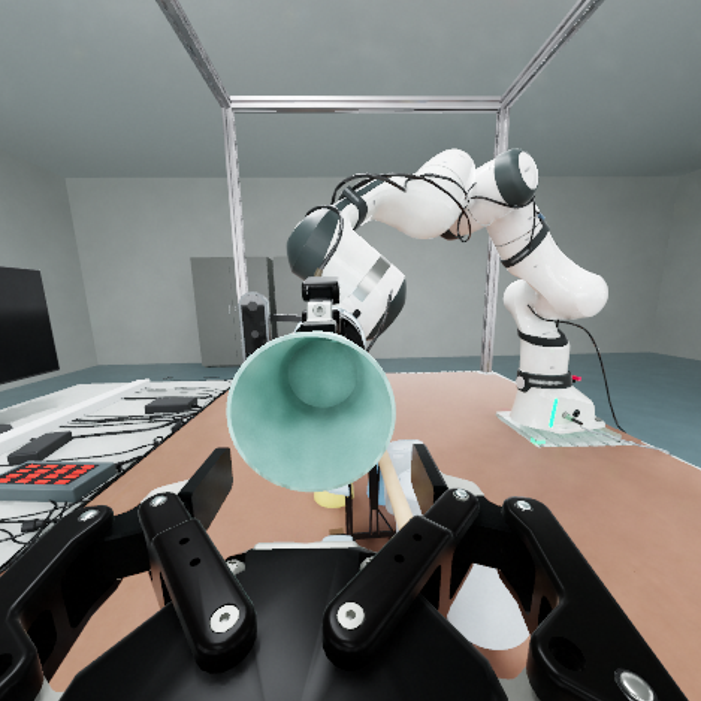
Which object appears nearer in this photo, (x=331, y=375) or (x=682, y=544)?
(x=331, y=375)

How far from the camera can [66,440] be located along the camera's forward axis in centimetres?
81.6

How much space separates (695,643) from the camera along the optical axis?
304 millimetres

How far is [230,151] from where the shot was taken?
4.293 feet

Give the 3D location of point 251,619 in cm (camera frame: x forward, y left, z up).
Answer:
(6.1, 2.0, -5.5)

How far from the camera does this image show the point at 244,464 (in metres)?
0.681

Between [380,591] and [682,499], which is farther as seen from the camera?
[682,499]

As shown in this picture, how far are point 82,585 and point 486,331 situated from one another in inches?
60.09

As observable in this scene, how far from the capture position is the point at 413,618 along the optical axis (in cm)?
6.6

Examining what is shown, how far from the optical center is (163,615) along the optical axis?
6.8cm

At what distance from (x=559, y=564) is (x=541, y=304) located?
813 mm

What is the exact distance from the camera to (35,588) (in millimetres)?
72

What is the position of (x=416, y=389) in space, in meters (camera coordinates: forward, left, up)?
(1.226, -0.266, -0.159)

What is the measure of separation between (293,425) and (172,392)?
1.302 m

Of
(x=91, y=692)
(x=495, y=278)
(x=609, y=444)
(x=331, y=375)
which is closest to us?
(x=91, y=692)

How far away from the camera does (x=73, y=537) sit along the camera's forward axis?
87 mm

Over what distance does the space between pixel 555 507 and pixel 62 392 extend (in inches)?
69.18
